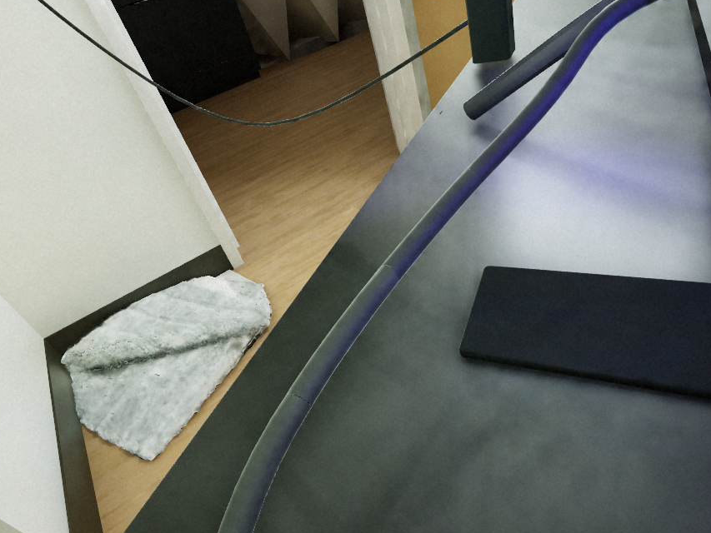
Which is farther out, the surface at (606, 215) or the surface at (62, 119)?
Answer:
surface at (62, 119)
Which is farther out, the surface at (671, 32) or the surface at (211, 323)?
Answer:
surface at (211, 323)
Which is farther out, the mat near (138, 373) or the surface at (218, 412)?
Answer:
mat near (138, 373)
